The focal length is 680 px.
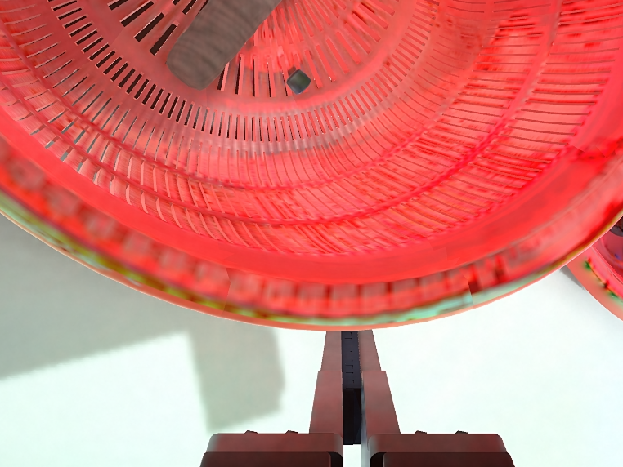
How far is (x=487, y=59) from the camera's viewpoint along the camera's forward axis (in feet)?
0.804

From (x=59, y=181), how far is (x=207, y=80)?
89 mm

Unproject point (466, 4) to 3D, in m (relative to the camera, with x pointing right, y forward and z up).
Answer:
(0.059, 0.255, 0.087)

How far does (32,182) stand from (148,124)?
0.284 ft

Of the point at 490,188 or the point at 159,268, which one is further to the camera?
the point at 490,188

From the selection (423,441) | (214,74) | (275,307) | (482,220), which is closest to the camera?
(423,441)

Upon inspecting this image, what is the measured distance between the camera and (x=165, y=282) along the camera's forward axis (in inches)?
5.54

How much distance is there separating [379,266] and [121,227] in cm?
6.4

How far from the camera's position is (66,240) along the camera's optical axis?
0.132 m

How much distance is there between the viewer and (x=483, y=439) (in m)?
0.129

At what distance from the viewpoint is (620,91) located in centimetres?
20.0

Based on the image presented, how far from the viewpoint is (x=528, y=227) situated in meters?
0.179

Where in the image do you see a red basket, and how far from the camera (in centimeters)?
[578,119], 20.4 centimeters

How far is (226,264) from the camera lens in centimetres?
14.7

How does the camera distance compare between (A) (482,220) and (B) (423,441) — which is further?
(A) (482,220)

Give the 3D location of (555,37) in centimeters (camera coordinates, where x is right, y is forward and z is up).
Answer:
(8.3, 22.9, 6.7)

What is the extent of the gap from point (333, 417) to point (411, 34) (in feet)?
0.516

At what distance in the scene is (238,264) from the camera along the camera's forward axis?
0.150 meters
